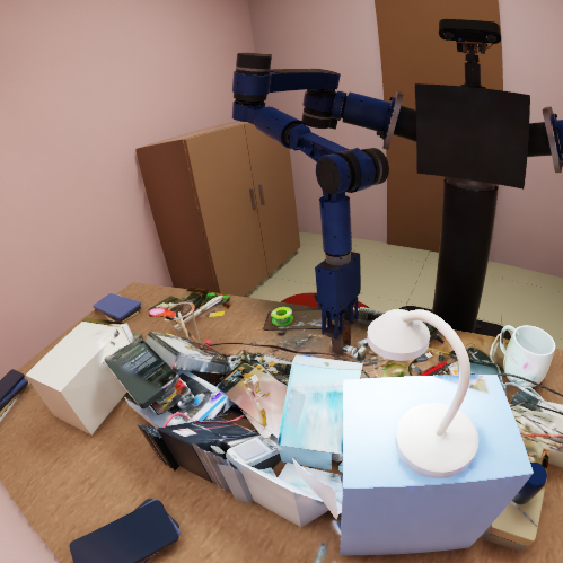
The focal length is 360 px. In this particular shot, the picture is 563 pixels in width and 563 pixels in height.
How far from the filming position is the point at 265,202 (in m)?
2.35

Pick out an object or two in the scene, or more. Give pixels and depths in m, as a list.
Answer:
- large white box [77, 368]: 0.544 m
- desk lamp [446, 442]: 0.252 m
- mug [535, 349]: 0.558 m

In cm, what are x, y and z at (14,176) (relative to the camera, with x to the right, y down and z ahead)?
(-122.5, -53.4, 128.5)

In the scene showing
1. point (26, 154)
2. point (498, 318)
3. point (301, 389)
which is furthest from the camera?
point (498, 318)

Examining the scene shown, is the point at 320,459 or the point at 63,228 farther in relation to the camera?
the point at 63,228

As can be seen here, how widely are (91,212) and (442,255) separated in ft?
5.51

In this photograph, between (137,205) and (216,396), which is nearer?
(216,396)

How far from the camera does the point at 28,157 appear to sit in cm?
133.1

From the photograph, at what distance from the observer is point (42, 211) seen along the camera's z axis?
4.762 feet

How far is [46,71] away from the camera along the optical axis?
4.210ft

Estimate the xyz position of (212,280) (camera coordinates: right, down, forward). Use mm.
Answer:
(-402, -10, 2061)

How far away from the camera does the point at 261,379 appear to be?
57.1 centimetres

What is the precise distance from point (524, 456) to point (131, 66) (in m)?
2.31

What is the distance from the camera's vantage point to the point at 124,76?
5.518 feet

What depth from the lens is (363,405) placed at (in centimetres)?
32.2

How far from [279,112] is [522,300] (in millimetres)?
2105

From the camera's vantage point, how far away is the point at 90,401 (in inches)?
21.91

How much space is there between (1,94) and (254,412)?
1.75m
